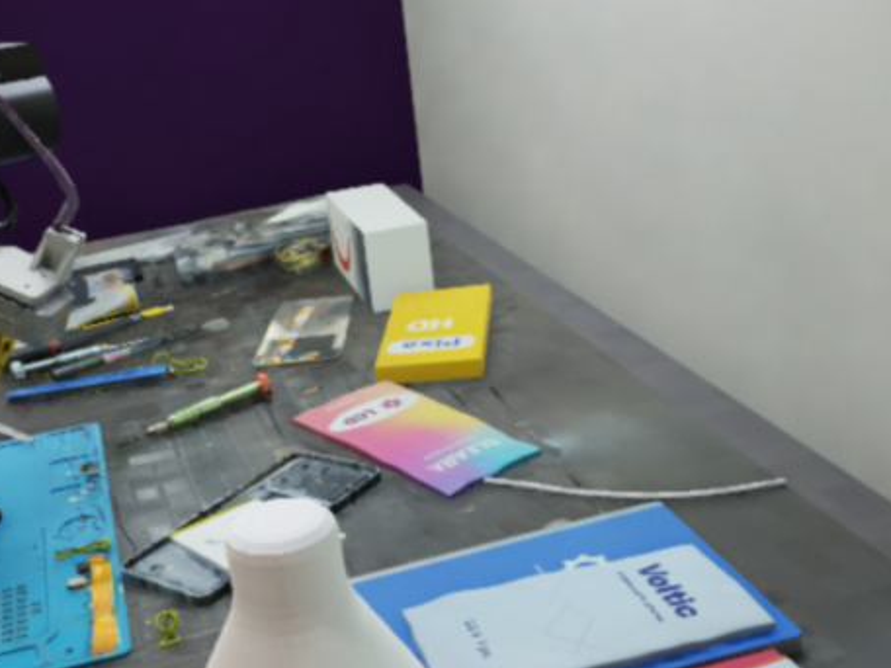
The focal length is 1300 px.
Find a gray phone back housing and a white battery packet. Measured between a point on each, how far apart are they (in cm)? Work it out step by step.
Gray phone back housing: pixel (339, 491), depth: about 83.9 cm
White battery packet: pixel (540, 645), depth: about 62.6 cm
Difference in the image plane: about 11.1 cm
Depth difference = 83.9 - 62.6 = 21.3 cm
Total distance = sqrt(difference in the image plane^2 + depth difference^2) = sqrt(11.1^2 + 21.3^2) = 24.0 cm
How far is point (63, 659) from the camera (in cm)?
69.7
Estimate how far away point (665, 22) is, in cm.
94.0
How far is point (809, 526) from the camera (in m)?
0.735
